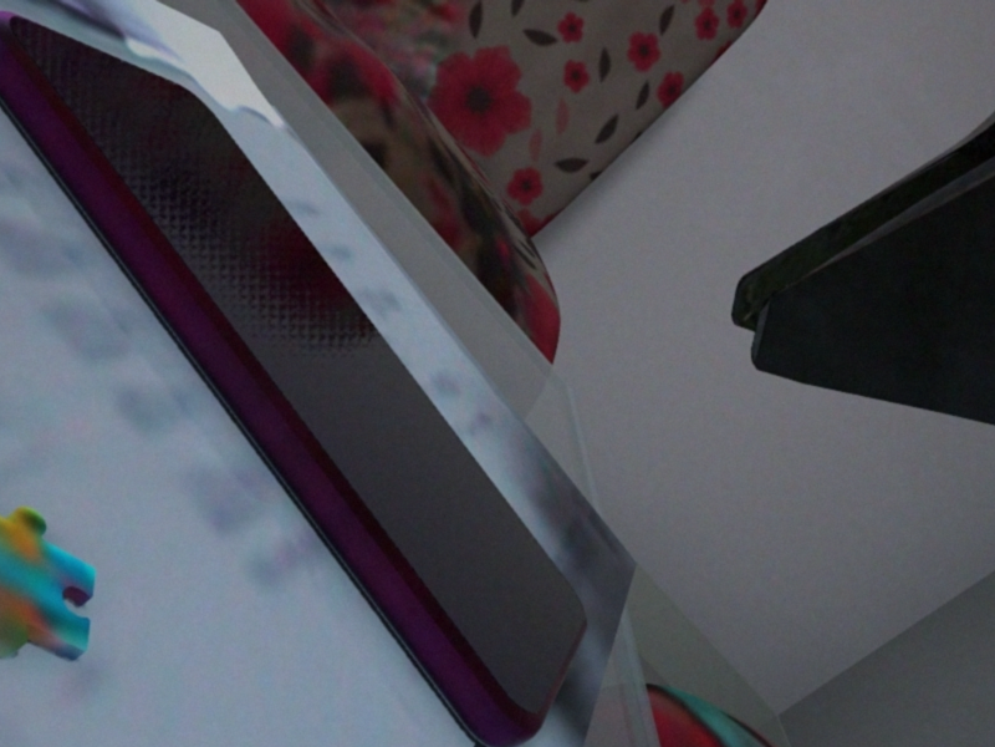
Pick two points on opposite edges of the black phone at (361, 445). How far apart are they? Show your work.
Real span ~ 16.7 cm
Opposite edges: (53, 29), (552, 703)
Span in the image = sqrt((552 - 53)**2 + (703 - 29)**2) = 839 px
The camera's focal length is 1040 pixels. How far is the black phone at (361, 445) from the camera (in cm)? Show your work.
Distance = focal length * real span / span in the image = 1040 * 16.7 / 839 = 20.7 cm
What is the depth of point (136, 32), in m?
0.291
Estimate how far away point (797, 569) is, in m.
1.909
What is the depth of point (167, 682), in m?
0.127
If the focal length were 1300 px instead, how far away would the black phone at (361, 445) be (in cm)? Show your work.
Distance = focal length * real span / span in the image = 1300 * 16.7 / 839 = 25.9 cm
